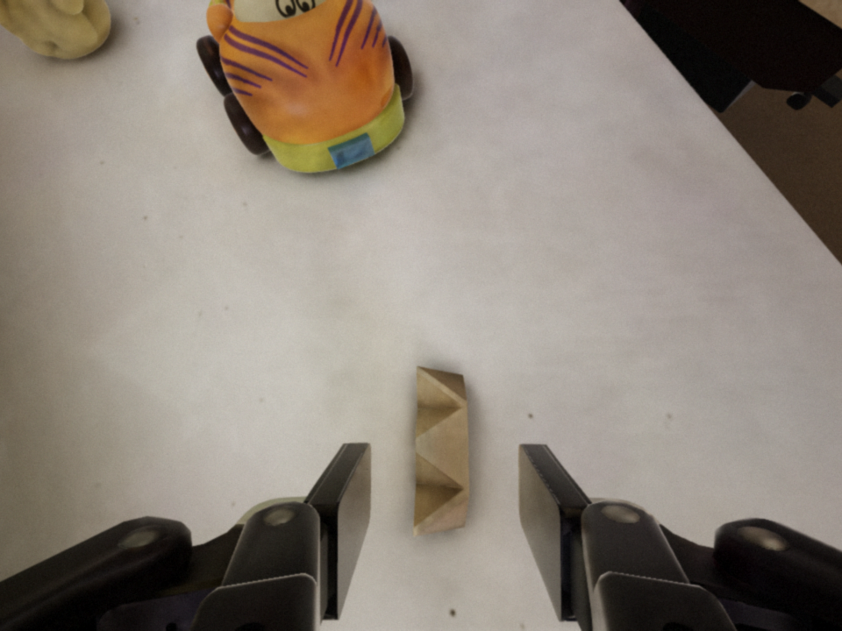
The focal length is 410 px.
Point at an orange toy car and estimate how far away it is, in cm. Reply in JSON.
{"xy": [308, 110], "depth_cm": 18.5}
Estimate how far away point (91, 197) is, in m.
0.220
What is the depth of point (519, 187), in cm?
22.2
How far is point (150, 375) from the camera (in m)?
0.193
